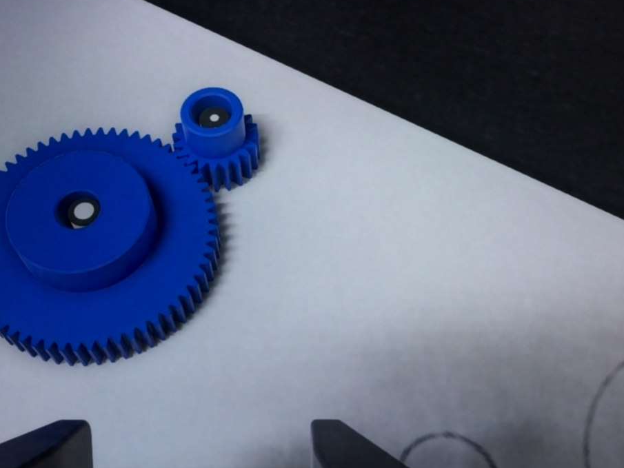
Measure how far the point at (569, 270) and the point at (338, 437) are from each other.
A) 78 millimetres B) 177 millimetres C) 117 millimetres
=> C
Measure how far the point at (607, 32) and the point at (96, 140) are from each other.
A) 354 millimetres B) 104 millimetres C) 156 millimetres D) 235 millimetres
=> C
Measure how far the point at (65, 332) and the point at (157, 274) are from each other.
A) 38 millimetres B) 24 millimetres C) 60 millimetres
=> B
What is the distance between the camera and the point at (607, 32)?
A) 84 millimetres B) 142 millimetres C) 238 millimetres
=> C
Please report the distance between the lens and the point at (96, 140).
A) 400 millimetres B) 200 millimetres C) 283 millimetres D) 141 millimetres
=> B
